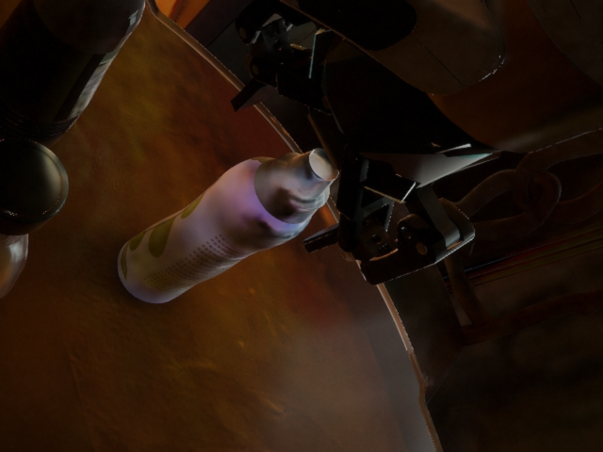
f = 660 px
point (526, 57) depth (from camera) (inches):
6.8
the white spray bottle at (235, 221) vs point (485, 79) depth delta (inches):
7.4
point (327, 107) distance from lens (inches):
11.3
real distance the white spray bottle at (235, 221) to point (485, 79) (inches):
8.3
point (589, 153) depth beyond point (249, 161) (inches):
24.9
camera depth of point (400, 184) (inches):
11.0
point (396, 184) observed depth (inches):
11.1
